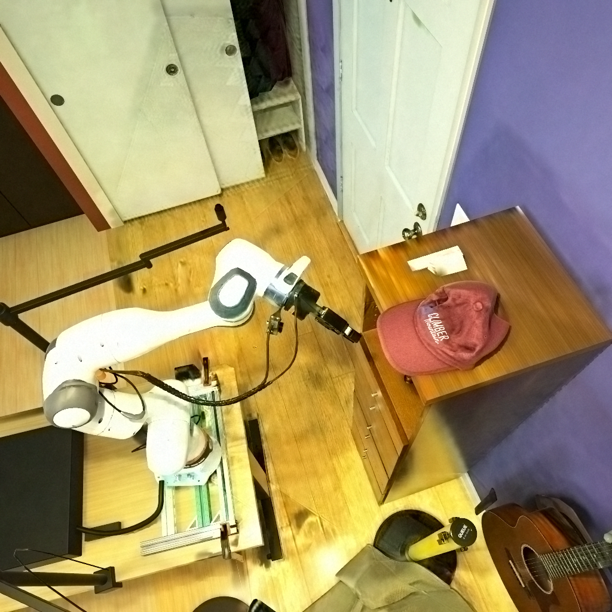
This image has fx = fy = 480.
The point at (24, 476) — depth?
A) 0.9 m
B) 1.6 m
B) 1.6 m

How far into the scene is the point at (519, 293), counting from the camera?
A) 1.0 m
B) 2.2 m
A) 1.0 m

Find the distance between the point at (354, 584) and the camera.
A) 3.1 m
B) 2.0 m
B) 2.0 m

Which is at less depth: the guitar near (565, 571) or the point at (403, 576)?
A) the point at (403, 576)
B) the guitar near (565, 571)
B) the guitar near (565, 571)

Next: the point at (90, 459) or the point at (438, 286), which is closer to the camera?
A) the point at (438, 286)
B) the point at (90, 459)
A) the point at (438, 286)

